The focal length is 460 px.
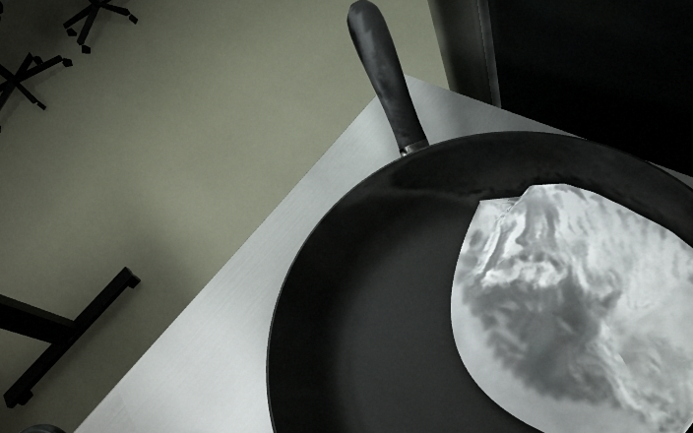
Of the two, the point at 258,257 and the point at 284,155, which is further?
the point at 284,155

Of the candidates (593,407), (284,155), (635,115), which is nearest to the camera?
(593,407)

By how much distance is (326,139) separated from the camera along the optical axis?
5.965 feet

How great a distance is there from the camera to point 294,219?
0.467 m

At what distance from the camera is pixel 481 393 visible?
32.2 centimetres

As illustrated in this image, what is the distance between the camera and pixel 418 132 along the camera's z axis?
15.48 inches

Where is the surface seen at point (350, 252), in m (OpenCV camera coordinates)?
(0.004, 0.031, 0.397)

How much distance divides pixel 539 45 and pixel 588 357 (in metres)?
0.250

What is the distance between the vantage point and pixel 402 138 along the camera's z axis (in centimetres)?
39.6

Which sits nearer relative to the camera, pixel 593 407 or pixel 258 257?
pixel 593 407

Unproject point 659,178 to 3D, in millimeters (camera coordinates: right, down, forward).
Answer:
(203, -25, 300)

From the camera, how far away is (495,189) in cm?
38.6

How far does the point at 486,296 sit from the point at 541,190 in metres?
0.094

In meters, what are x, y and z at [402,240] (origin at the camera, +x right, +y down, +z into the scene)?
(0.049, 0.021, 0.404)

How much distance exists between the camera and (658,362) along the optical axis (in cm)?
28.6

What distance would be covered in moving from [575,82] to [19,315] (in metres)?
1.738

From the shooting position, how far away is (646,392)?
28.1 cm

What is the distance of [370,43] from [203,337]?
313mm

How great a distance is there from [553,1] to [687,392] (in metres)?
0.277

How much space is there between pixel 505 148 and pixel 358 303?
0.567 feet

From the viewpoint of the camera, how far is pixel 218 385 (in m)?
0.404

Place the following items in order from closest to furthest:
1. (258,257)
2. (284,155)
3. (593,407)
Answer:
(593,407), (258,257), (284,155)

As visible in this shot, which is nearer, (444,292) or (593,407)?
(593,407)
